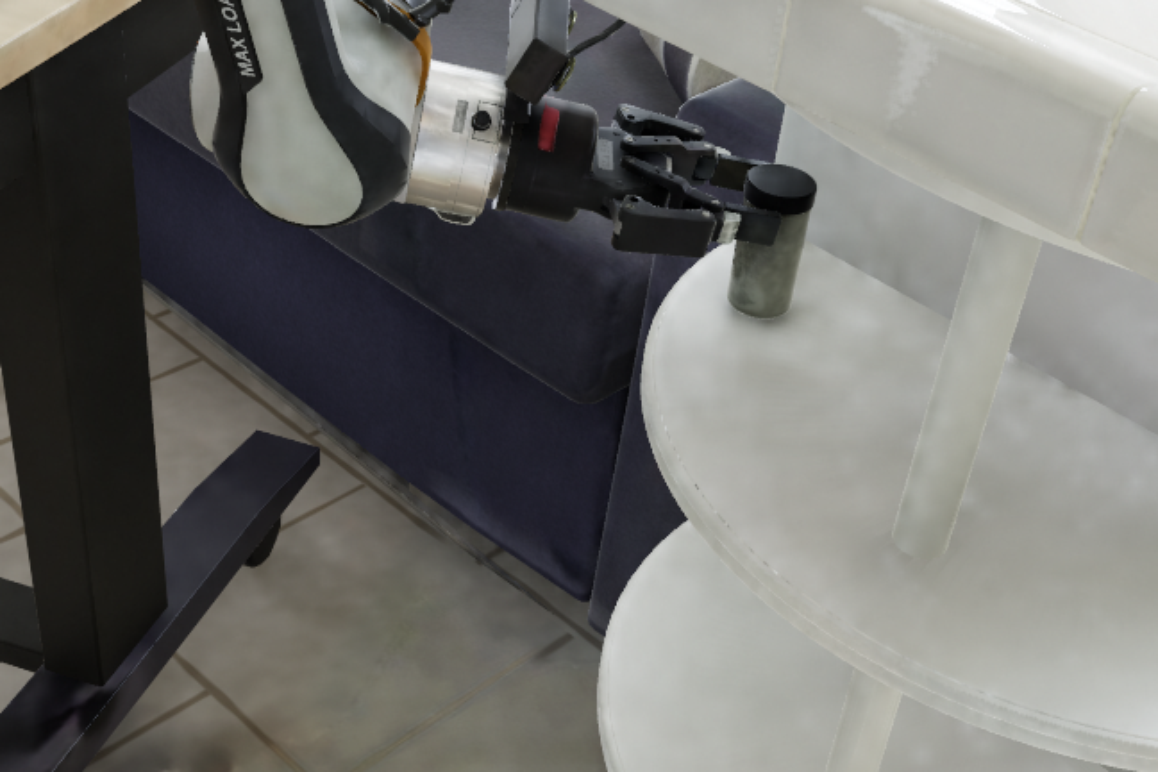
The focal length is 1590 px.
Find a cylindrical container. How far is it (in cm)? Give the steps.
Position in the image: (772, 279)
Edge pixels: (734, 253), (798, 267)
Apparent size = √((798 − 734)² + (267 − 253)²) = 66 px
True size ≈ 4.2 cm
Distance = focal length × true size / apparent size = 1590 × 4.2 / 66 = 101.2 cm
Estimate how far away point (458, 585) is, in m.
1.67
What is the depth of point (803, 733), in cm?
110.3
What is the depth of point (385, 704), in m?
1.53
